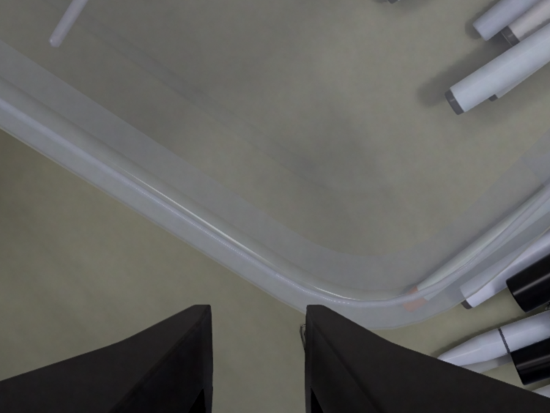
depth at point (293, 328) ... 35cm
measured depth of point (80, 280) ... 34cm
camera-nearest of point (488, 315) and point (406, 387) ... point (406, 387)
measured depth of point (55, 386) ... 6cm
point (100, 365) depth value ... 7cm
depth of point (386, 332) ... 35cm
